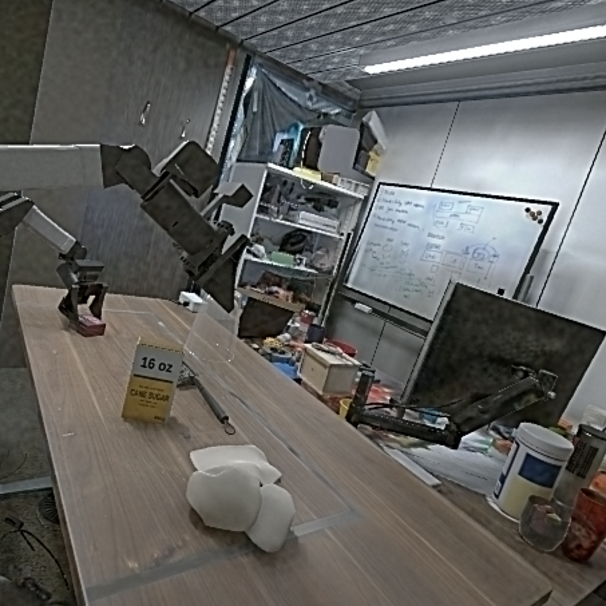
Measured point to point, the wooden box at column 327, row 367 and the translucent cup at column 210, row 332 are 747 mm apart.
Measured from the camera, the farther of the red cup at column 590, row 510 and the point at column 276, row 527 is the red cup at column 590, row 510.
The translucent cup at column 210, row 332 sits 640 mm from the camera.
The distance from the camera to the canister at column 545, row 451 comes out to 1122 mm.
